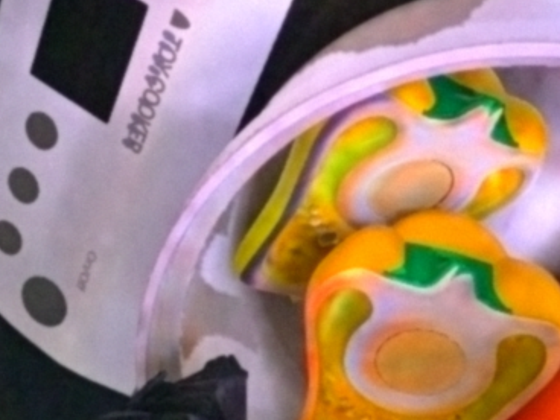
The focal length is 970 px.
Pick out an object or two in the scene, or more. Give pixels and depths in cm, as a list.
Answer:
- toy food (458, 359): 16.6 cm

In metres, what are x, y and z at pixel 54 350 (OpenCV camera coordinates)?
(-0.053, 0.033, 0.230)

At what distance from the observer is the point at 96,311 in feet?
0.727

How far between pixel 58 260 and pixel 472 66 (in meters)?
0.124

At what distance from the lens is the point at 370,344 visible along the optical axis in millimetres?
166

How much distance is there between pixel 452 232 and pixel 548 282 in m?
0.018

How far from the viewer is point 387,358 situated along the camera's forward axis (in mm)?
168

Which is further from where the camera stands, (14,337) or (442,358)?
(14,337)

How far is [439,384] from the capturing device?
0.556ft

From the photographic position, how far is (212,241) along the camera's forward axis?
6.66 inches

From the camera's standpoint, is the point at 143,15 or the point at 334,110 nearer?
the point at 334,110

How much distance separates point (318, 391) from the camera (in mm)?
177

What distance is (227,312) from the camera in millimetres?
189

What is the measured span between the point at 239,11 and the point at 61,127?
4.9cm

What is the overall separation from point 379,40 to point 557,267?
0.233ft

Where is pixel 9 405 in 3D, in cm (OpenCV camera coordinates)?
(-7.9, 5.7, 28.5)

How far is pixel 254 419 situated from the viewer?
7.36 inches
